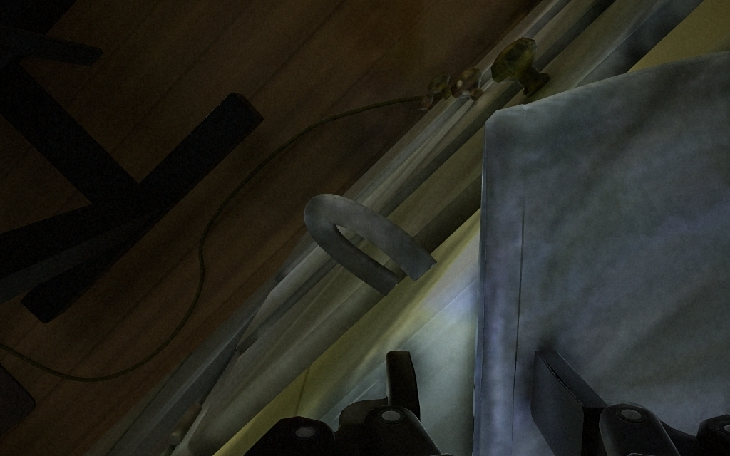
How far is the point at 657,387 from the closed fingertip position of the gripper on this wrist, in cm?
6.0

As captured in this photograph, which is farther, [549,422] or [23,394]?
[23,394]

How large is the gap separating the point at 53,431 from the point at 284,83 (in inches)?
36.90

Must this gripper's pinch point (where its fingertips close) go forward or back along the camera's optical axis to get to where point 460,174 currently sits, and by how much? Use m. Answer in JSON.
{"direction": "forward", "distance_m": 0.121}

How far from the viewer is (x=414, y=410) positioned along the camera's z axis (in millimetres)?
124

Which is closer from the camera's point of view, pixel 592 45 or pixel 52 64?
pixel 592 45

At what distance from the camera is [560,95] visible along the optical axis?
0.456 ft

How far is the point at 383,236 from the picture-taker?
148 millimetres

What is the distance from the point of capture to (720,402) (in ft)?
0.559

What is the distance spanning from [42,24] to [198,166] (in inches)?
13.07

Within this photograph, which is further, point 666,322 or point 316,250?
point 316,250

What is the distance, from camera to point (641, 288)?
0.155 m

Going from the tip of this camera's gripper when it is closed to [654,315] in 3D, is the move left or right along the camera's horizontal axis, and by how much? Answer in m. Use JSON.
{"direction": "right", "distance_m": 0.054}

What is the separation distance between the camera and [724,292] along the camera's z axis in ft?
0.517

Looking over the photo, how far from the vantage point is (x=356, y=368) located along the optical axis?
173mm

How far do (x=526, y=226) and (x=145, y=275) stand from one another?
1.115 meters

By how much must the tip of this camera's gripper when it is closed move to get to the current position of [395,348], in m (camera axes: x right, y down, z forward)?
(-0.023, -0.008, 0.004)

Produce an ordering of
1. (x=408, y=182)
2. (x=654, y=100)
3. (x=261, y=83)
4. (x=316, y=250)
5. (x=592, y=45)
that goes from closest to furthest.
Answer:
(x=654, y=100) < (x=592, y=45) < (x=408, y=182) < (x=316, y=250) < (x=261, y=83)

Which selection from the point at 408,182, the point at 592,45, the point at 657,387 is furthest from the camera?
the point at 408,182

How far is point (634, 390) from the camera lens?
0.167 metres

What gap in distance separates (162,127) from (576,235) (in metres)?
1.054

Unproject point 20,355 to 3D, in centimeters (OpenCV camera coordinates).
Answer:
(-75.2, 27.9, 116.5)

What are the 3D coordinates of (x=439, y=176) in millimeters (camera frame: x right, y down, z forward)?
(46, -32, 331)

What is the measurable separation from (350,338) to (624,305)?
97mm

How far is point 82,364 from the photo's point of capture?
117.5cm

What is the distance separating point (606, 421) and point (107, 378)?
1.256 metres

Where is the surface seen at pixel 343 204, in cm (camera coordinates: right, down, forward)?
(-0.6, -0.7, 14.8)
